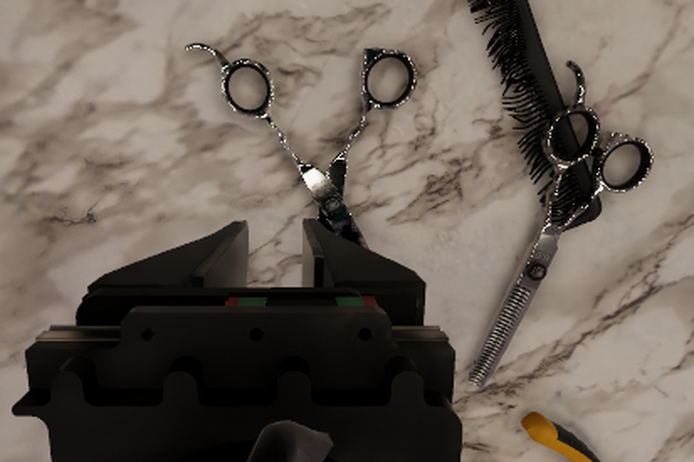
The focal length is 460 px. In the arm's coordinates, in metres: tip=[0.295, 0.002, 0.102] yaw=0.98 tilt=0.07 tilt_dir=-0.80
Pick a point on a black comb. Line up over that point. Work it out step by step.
Black comb: pixel (531, 46)
Where the gripper would land: (278, 221)
Gap right in the picture ≈ 0.115 m
Gap up in the picture ≈ 0.083 m
Picture right, in the arm's axes = (cos(yaw), sin(yaw)) = (cos(0.98), sin(0.98)) = (0.557, 0.830)
Picture up, in the arm's axes = (-sin(yaw), cos(yaw)) = (-0.830, 0.557)
Move = gap right × picture right + gap up × picture up = 0.115 × (0.557, 0.830) + 0.083 × (-0.830, 0.557) = (-0.005, 0.142) m
New position = tip + move = (0.295, 0.002) + (-0.005, 0.142) = (0.290, 0.144) m
Distance to move = √((-0.005)² + 0.142²) = 0.142 m
Lined up to begin with (within 0.02 m)? 0.142 ≥ 0.02, so no
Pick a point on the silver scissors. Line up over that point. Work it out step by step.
Silver scissors: pixel (520, 293)
Where the gripper would land: (278, 221)
Gap right in the picture ≈ 0.124 m
Gap up in the picture ≈ -0.035 m
Picture right, in the arm's axes = (cos(yaw), sin(yaw)) = (cos(0.98), sin(0.98)) = (0.557, 0.830)
Picture up, in the arm's axes = (-sin(yaw), cos(yaw)) = (-0.830, 0.557)
Move = gap right × picture right + gap up × picture up = 0.124 × (0.557, 0.830) + (-0.035) × (-0.830, 0.557) = (0.098, 0.083) m
New position = tip + move = (0.295, 0.002) + (0.098, 0.083) = (0.393, 0.085) m
Distance to move = √(0.098² + 0.083²) = 0.128 m
Lined up to begin with (within 0.02 m)? 0.128 ≥ 0.02, so no
